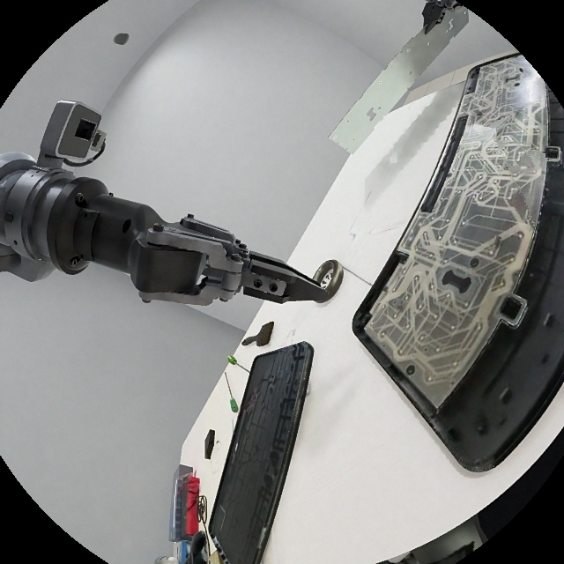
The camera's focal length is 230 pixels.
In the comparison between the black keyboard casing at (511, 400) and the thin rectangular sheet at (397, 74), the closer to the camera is the black keyboard casing.
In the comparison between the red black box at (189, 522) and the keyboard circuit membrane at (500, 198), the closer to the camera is the keyboard circuit membrane.
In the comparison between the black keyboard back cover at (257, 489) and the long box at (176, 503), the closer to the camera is the black keyboard back cover.
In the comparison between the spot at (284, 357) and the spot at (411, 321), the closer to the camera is the spot at (411, 321).
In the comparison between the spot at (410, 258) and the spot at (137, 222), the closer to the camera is the spot at (137, 222).
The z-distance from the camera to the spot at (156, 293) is 4.3 in.
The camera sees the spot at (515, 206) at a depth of 3.9 in.
